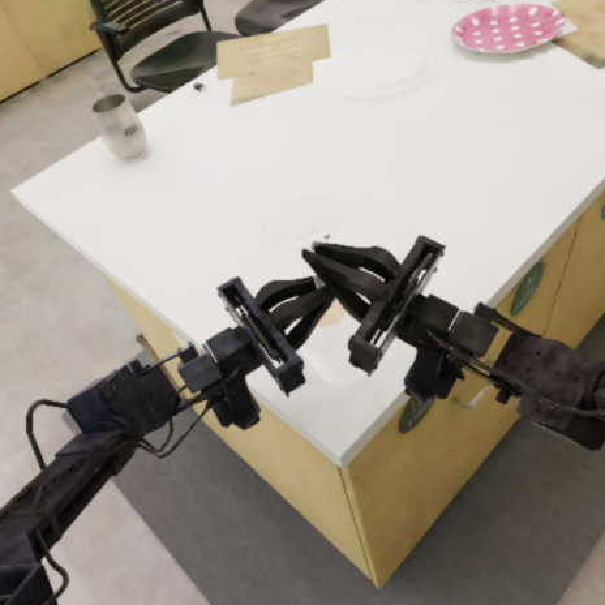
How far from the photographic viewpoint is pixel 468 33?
3.913 ft

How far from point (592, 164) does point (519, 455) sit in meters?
0.916

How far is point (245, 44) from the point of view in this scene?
138.9 centimetres

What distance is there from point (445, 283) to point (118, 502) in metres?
1.333

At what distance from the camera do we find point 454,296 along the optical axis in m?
0.692

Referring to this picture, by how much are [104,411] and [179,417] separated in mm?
1391

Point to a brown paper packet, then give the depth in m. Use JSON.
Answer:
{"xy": [270, 48], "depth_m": 1.342}

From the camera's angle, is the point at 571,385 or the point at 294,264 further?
the point at 294,264

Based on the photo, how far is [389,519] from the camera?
935 millimetres

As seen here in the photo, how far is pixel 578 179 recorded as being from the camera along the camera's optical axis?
0.806m

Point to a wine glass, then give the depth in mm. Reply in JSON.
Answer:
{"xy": [303, 215], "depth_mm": 495}

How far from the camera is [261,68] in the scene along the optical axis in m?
1.279

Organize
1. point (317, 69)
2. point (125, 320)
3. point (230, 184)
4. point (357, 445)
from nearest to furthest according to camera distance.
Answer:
point (357, 445)
point (230, 184)
point (317, 69)
point (125, 320)

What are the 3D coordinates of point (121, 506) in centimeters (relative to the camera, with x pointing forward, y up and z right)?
(154.8, -64.7, -57.1)

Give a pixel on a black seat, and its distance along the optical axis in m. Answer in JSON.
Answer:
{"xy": [176, 78], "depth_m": 2.179}

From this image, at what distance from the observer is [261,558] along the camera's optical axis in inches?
53.69

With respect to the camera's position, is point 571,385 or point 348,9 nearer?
point 571,385

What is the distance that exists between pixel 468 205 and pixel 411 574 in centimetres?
97.8

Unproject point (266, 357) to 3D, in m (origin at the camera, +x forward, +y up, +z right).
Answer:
(0.478, -0.054, -0.034)

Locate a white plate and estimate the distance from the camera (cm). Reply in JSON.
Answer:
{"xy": [380, 74], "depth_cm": 111.1}

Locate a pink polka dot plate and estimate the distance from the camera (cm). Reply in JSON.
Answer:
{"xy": [498, 31], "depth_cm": 117.5}

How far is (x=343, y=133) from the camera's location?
3.345ft
